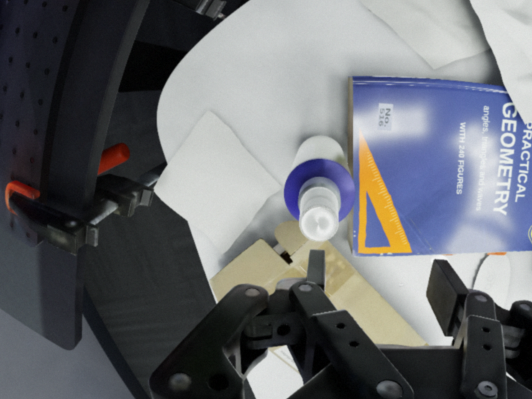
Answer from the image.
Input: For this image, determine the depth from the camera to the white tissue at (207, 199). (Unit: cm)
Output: Roughly 38.8 cm from the viewpoint.
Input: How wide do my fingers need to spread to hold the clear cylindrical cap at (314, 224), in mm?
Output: It measures about 21 mm.
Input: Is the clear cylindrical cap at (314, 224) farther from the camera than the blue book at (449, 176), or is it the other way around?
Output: That's the blue book.
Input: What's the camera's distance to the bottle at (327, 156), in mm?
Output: Somewhere near 247 mm.
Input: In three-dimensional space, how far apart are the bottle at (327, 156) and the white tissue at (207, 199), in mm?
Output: The distance is about 195 mm.
